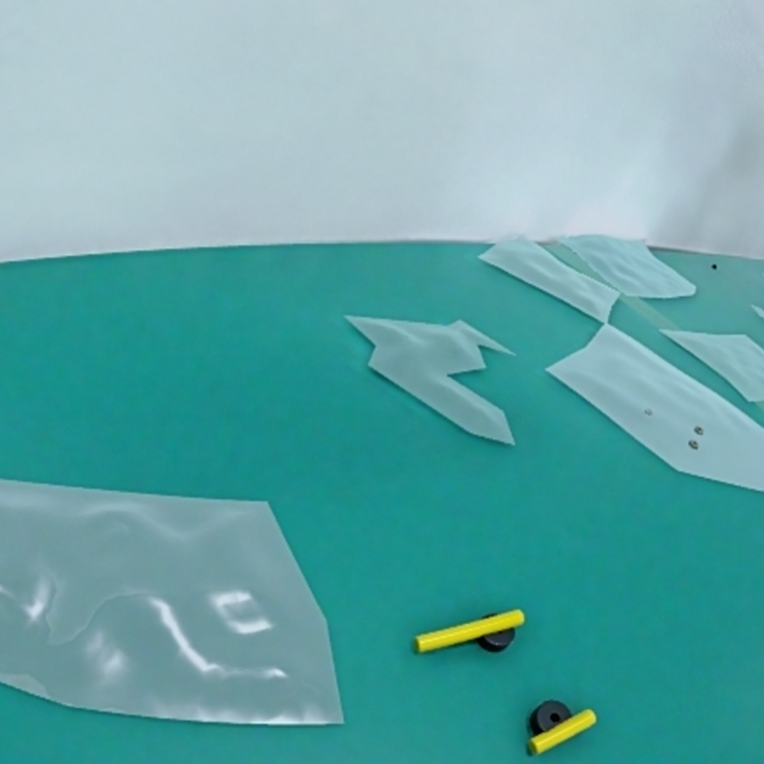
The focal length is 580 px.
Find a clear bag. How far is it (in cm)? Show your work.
Position in the image: (551, 275)
Endpoints: (495, 244), (611, 304)
Size in pixels = sqrt((611 - 495)^2 + (304 - 244)^2) = 131 px
Real size: about 10.5 cm
Depth = focal length * real size / size in pixels = 580 * 10.5 / 131 = 46.5 cm
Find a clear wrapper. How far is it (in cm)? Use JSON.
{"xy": [433, 347], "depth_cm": 28.8}
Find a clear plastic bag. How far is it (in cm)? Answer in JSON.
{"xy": [197, 612], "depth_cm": 13.6}
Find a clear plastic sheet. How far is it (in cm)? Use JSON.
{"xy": [745, 444], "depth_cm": 29.7}
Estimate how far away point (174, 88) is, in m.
0.27
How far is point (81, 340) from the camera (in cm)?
23.4
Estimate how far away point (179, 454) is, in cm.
19.5
